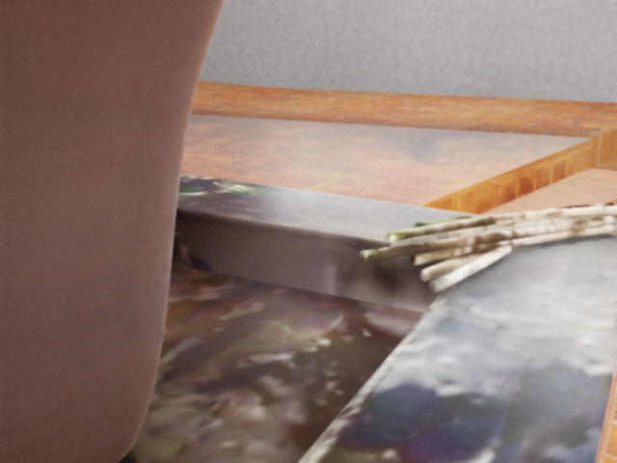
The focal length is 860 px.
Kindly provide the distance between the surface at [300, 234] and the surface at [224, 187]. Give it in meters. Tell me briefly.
Around 0.061 m, point to point.
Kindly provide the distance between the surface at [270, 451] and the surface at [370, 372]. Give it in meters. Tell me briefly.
Around 0.049 m, point to point.
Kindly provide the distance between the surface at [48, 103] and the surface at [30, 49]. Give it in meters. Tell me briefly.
Around 0.010 m, point to point.
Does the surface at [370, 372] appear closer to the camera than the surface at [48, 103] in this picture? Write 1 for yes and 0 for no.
0
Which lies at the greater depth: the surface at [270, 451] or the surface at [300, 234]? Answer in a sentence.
I think the surface at [300, 234].
